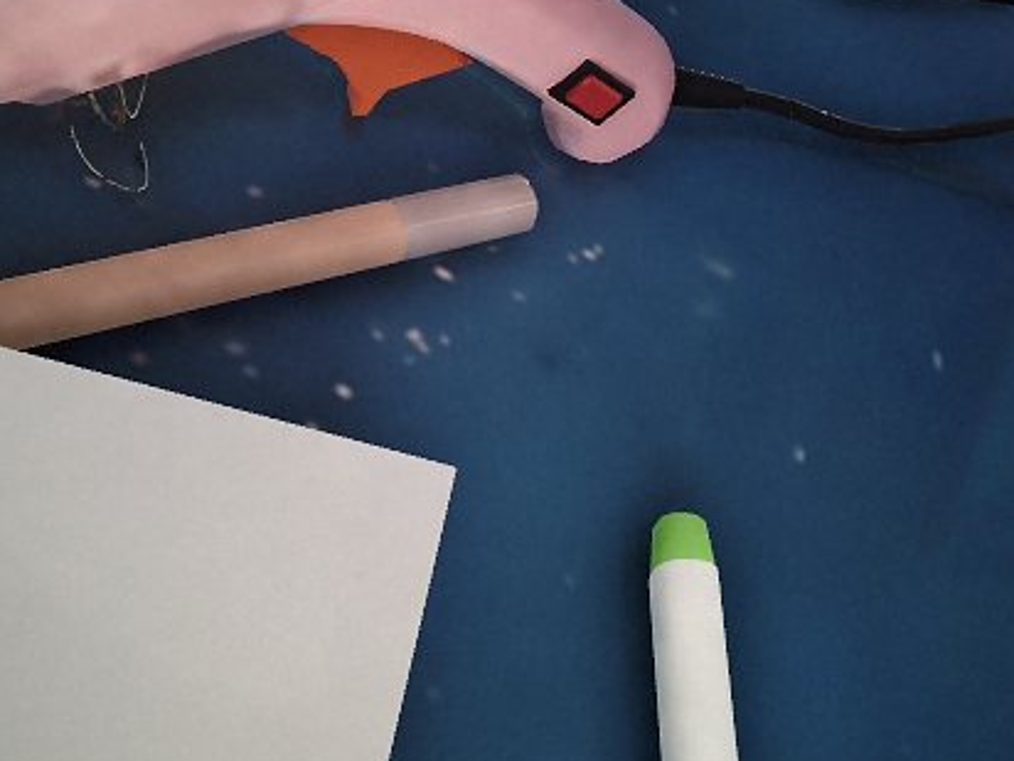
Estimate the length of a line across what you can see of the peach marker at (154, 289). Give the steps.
Actual span ≈ 1.2 cm
Edge pixels: (146, 251), (160, 317)
Apparent span = √((160 - 146)² + (317 - 251)²) = 67 px
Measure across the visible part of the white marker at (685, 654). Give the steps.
Actual span ≈ 1.1 cm
Edge pixels: (655, 657), (725, 652)
Apparent span = √((725 - 655)² + (657 - 652)²) = 70 px
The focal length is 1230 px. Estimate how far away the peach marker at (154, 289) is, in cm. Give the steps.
Distance from the camera = focal length × actual span / apparent span = 1230 × 1.2 / 67 = 22.0 cm
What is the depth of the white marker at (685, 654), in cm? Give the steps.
Distance from the camera = focal length × actual span / apparent span = 1230 × 1.1 / 70 = 19.3 cm
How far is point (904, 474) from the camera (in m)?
0.248
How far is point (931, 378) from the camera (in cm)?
26.7
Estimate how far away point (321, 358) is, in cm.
22.4
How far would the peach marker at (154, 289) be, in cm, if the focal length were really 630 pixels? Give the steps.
Distance from the camera = focal length × actual span / apparent span = 630 × 1.2 / 67 = 11.3 cm
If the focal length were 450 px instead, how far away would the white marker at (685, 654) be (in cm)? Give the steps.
Distance from the camera = focal length × actual span / apparent span = 450 × 1.1 / 70 = 7.1 cm
